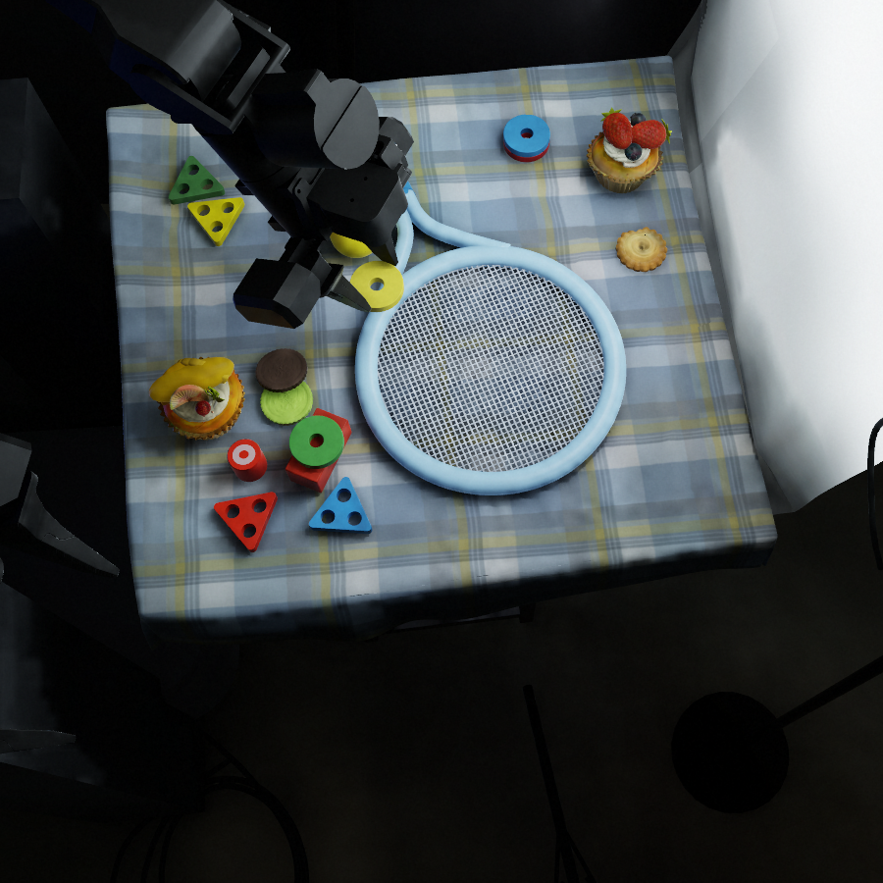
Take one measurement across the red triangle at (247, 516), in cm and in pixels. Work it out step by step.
Physical size: about 4.5 cm
Opposite edges: (232, 530), (275, 493)
Size in pixels = sqrt((275 - 232)^2 + (530 - 493)^2) = 57 px
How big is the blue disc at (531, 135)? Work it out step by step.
Physical size: about 4.4 cm
Opposite edges: (503, 135), (550, 135)
Size in pixels = 550 - 503 = 47 px
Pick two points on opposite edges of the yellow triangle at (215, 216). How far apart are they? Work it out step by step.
Physical size: about 4.6 cm
Opposite edges: (201, 227), (240, 197)
Size in pixels = sqrt((240 - 201)^2 + (227 - 197)^2) = 49 px
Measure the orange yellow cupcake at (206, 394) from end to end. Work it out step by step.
Physical size: about 6.9 cm
Opposite edges: (163, 419), (238, 376)
Size in pixels = sqrt((238 - 163)^2 + (419 - 376)^2) = 86 px
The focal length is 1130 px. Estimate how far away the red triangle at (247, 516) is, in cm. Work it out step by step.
Distance = focal length * physical size / size in pixels = 1130 * 4.5 / 57 = 89.2 cm
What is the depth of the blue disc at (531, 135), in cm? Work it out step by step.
Distance = focal length * physical size / size in pixels = 1130 * 4.4 / 47 = 105.8 cm
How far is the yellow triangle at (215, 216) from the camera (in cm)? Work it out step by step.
Distance = focal length * physical size / size in pixels = 1130 * 4.6 / 49 = 106.1 cm
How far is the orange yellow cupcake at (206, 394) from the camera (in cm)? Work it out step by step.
Distance = focal length * physical size / size in pixels = 1130 * 6.9 / 86 = 90.7 cm
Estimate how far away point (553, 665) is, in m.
1.62
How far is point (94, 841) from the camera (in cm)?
152.5
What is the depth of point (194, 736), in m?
1.52
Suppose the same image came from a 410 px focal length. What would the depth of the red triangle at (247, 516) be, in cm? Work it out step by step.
Distance = focal length * physical size / size in pixels = 410 * 4.5 / 57 = 32.4 cm
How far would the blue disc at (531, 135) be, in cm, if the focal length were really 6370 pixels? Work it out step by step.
Distance = focal length * physical size / size in pixels = 6370 * 4.4 / 47 = 596.3 cm
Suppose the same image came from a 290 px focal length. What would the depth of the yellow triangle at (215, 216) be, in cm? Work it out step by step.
Distance = focal length * physical size / size in pixels = 290 * 4.6 / 49 = 27.2 cm
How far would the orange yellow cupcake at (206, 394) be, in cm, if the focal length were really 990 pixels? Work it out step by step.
Distance = focal length * physical size / size in pixels = 990 * 6.9 / 86 = 79.4 cm
